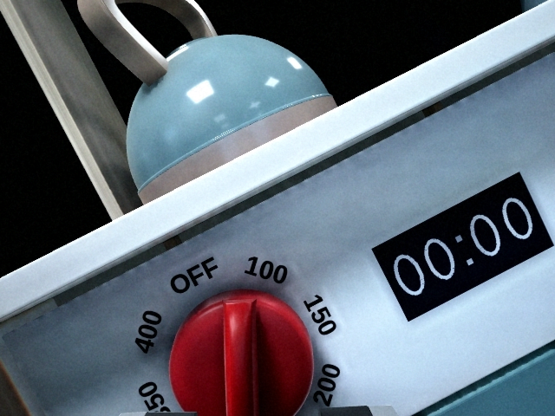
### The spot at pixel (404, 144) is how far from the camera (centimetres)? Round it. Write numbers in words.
Eleven centimetres

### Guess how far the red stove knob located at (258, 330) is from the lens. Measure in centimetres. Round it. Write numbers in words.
Ten centimetres

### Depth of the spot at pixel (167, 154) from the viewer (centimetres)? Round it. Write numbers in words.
Twenty centimetres

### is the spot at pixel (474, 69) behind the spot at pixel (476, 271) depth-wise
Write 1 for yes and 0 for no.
0

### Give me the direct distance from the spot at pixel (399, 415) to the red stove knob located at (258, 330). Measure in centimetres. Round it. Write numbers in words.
Five centimetres

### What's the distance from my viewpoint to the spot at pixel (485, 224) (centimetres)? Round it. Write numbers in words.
Twelve centimetres

